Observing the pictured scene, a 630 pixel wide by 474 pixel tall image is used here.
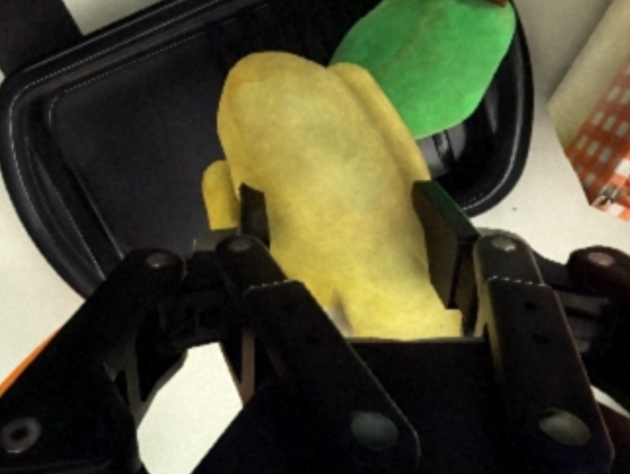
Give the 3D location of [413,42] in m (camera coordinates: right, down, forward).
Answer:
(0.035, -0.071, 0.198)

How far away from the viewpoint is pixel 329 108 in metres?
0.153

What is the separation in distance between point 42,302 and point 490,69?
0.914ft

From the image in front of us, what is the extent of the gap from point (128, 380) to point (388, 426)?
5.0 cm

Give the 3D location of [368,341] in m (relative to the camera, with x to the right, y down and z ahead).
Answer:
(0.009, 0.018, 0.106)

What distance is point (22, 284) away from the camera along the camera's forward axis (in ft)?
1.044

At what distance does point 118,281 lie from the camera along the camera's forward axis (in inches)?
4.31

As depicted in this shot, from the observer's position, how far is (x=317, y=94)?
154 mm

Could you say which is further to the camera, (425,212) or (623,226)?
(623,226)

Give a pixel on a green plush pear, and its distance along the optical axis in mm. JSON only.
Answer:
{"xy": [456, 61], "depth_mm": 199}

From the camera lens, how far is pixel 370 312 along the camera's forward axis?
0.160 metres

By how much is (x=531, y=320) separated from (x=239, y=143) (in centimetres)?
8.8

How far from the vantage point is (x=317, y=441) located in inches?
3.20

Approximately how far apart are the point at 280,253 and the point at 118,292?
6.5cm

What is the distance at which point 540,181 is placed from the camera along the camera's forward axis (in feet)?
1.015

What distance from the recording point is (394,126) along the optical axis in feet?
0.553

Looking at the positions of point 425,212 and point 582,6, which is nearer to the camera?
point 425,212
